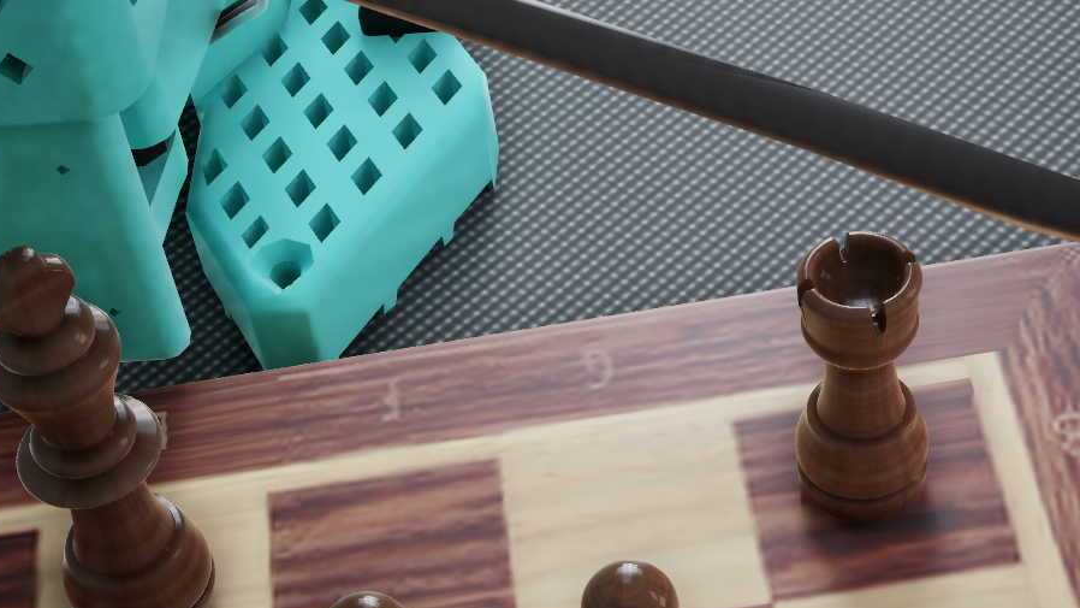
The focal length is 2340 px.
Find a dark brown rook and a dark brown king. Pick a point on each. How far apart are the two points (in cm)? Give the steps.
Dark brown rook: at (843, 415), depth ≈ 27.9 cm
Dark brown king: at (126, 548), depth ≈ 28.2 cm
Offset in the image plane ≈ 8.7 cm
Depth offset = 28.2 − 27.9 = 0.3 cm
Total distance = √(offset in the image plane² + depth offset²) = √(8.7² + 0.3²) = 8.7 cm
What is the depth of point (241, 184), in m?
0.35
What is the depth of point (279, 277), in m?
0.35
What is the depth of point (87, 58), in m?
0.27
